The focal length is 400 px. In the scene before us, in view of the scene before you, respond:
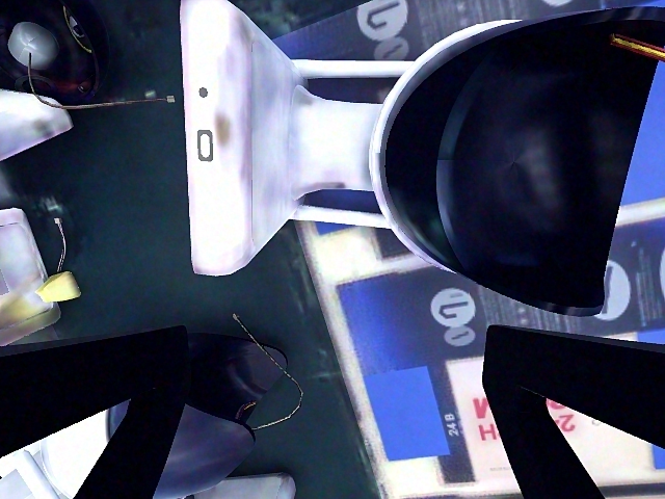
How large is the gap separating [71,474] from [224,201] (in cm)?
21.1

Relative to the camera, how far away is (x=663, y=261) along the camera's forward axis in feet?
0.842

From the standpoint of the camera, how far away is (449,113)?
5.71 inches

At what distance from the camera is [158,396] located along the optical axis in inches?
2.83

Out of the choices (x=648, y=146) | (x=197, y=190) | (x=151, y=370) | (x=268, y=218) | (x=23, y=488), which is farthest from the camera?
(x=23, y=488)

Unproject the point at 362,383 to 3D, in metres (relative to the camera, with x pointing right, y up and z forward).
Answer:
(0.023, -0.106, 0.318)

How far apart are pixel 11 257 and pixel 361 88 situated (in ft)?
1.001

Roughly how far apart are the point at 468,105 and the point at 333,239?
0.157 metres

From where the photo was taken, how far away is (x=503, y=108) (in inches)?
6.18

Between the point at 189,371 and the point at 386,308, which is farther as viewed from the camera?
the point at 386,308

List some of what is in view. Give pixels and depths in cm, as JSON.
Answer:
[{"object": "small yellow block", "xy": [67, 287], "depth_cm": 33.6}, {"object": "housing", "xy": [463, 148], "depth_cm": 16.0}]

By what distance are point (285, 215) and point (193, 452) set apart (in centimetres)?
14.7

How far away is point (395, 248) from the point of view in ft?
0.935

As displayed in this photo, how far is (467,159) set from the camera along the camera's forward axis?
0.163 metres

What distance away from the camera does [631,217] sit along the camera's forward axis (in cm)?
25.3

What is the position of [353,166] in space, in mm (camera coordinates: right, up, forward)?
(12, 46, 226)

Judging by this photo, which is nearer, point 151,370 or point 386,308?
point 151,370

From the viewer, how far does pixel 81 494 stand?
60 millimetres
